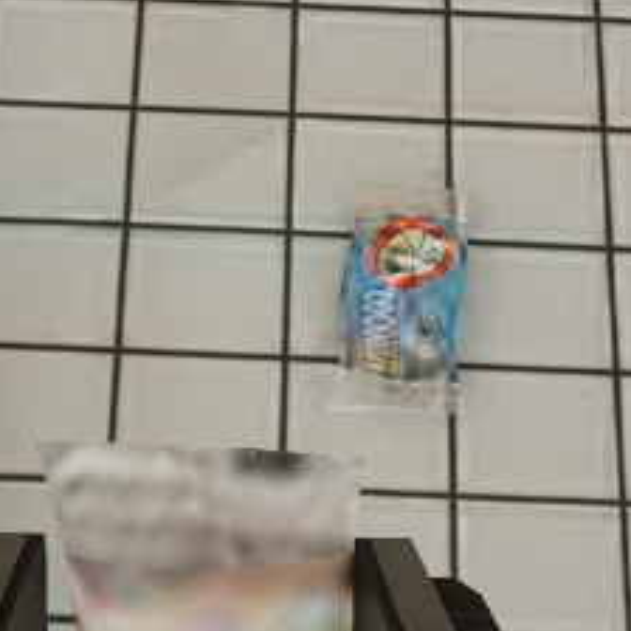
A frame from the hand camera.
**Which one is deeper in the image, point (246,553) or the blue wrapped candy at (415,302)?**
the blue wrapped candy at (415,302)

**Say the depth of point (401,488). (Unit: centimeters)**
36.0 cm

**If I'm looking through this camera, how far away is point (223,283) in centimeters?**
37.4 cm

